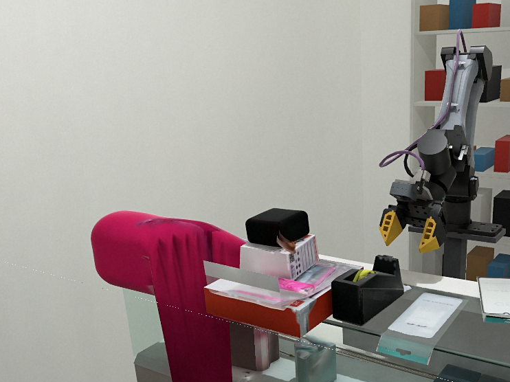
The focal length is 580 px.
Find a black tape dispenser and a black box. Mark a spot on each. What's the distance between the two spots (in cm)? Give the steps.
Black tape dispenser: at (383, 286), depth: about 97.9 cm
Black box: at (282, 230), depth: about 97.2 cm
Gap in the image plane: about 19.4 cm
Depth gap = 97.9 - 97.2 = 0.7 cm
Straight-line distance = sqrt(gap in the image plane^2 + depth gap^2) = sqrt(19.4^2 + 0.7^2) = 19.4 cm
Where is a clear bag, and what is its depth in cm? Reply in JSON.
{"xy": [271, 290], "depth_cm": 84.3}
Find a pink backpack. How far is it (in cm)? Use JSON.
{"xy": [150, 262], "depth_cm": 101.9}
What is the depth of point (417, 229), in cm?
138.6
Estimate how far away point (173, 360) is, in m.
1.075
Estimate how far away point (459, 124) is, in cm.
118.4
